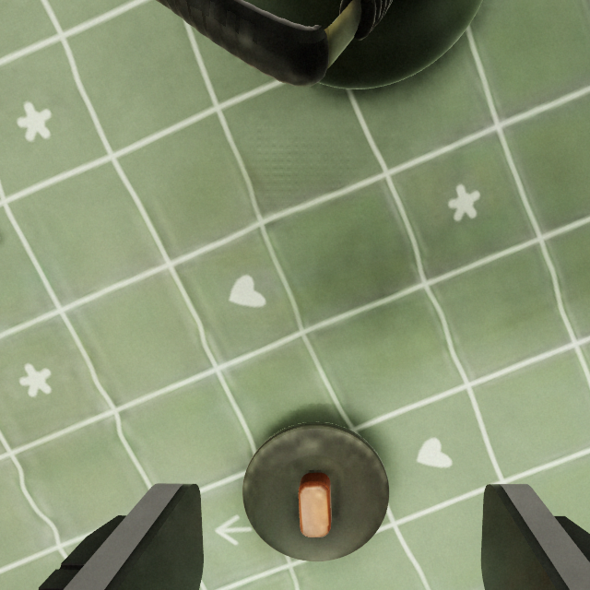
end effector to pixel <528, 390> axial: 97 mm
the dark pot lid near <314, 505> sideways distance from gripper: 12 mm left
pixel <528, 390> lateral side vs the fingertips: Right
end effector to the dark pot lid near <314, 505> axial: 72 mm
